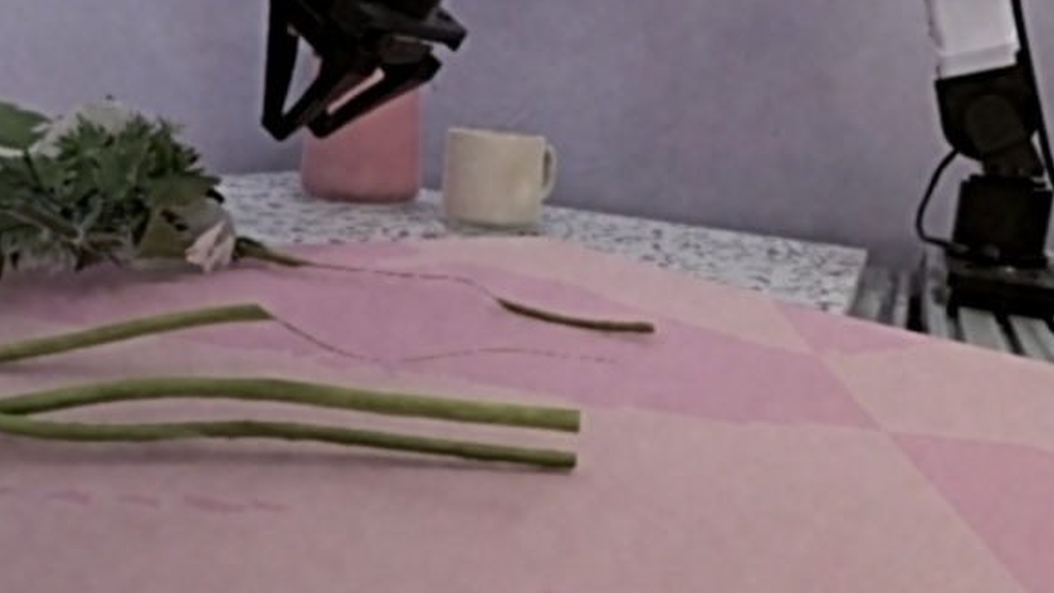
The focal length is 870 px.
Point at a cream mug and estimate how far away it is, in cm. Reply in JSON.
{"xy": [505, 167], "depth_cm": 76.3}
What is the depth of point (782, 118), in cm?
94.3
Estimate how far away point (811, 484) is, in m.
0.271
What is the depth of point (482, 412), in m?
0.239
